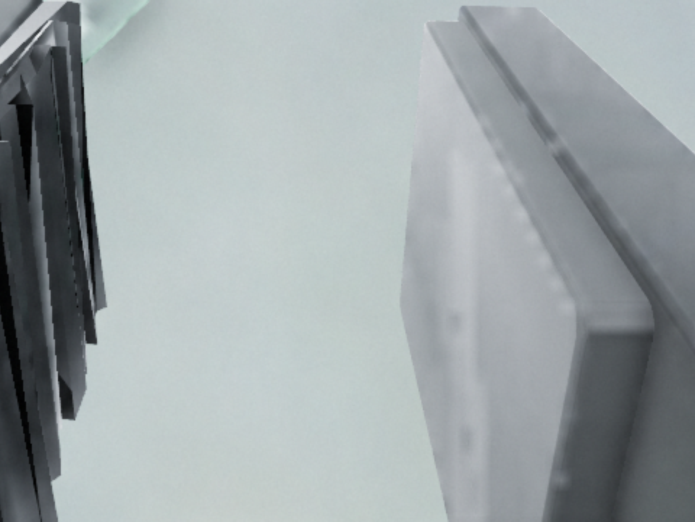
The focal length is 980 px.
Q: Depth to the spot at x=252, y=371, please. Answer in a sentence.
A: The estimated depth of the spot at x=252, y=371 from the camera is 203 mm.
Q: Depth to the spot at x=442, y=342, please. Answer in a sentence.
A: The estimated depth of the spot at x=442, y=342 from the camera is 69 mm.
Q: Depth to the spot at x=354, y=424, please. Answer in a sentence.
A: The estimated depth of the spot at x=354, y=424 from the camera is 204 mm.
Q: Depth to the spot at x=100, y=55, please. Answer in a sentence.
A: The estimated depth of the spot at x=100, y=55 from the camera is 204 mm.
Q: Depth to the spot at x=255, y=380, please. Answer in a sentence.
A: The estimated depth of the spot at x=255, y=380 from the camera is 203 mm.
Q: Depth to the spot at x=335, y=290, please. Answer in a sentence.
A: The estimated depth of the spot at x=335, y=290 from the camera is 206 mm.
